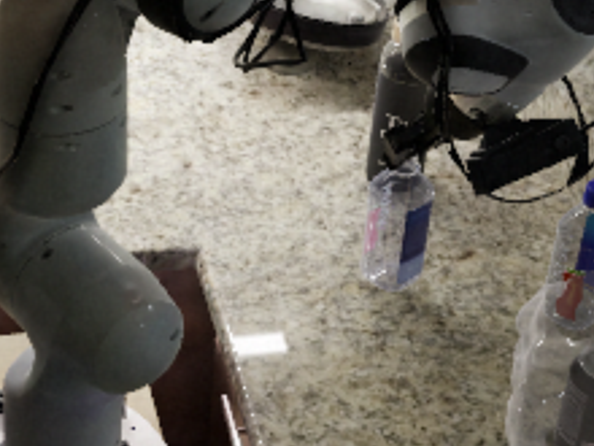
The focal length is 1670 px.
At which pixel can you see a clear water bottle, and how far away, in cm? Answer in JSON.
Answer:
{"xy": [400, 252], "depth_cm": 188.0}

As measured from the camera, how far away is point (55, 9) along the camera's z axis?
1.232 meters

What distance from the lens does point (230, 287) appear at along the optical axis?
193.5 centimetres

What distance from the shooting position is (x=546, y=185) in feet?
7.027

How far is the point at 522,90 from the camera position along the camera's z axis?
1623 millimetres

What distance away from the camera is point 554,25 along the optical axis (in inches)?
60.26

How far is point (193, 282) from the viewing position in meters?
2.058

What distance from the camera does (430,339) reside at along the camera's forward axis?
1.894m

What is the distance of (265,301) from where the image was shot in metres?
1.922
